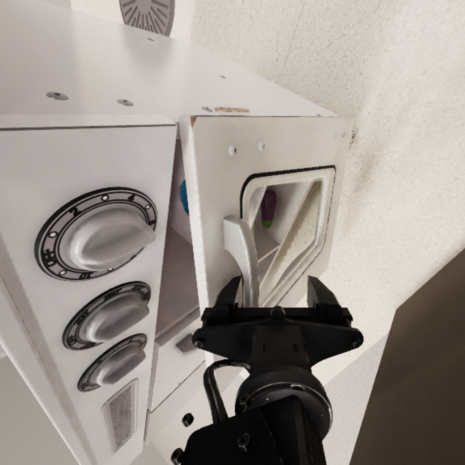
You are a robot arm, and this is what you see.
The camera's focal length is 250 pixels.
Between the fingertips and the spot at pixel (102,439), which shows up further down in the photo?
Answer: the spot at pixel (102,439)
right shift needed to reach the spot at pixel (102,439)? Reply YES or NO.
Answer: NO
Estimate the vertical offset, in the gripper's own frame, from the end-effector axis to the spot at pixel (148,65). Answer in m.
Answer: 0.19 meters up
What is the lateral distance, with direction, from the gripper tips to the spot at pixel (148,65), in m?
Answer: 0.11 meters left
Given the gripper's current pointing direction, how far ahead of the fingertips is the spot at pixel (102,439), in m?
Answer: around 0.05 meters
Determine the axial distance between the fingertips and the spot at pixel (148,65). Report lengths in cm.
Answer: around 5 centimeters
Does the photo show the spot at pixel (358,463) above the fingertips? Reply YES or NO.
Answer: NO
